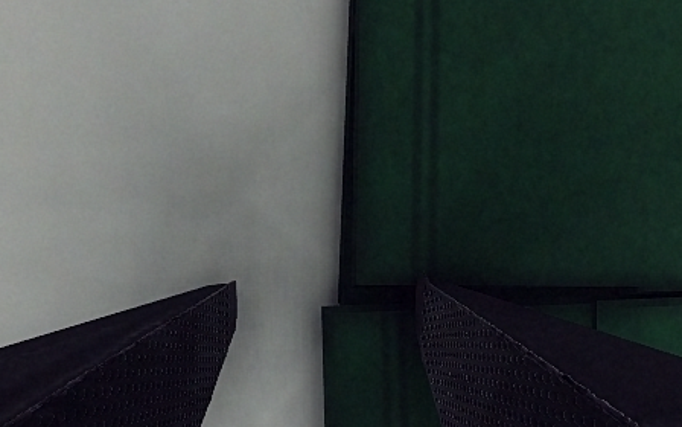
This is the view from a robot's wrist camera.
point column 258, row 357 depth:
13.3 cm
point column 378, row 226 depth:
11.7 cm
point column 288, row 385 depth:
13.3 cm
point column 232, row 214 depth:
13.0 cm
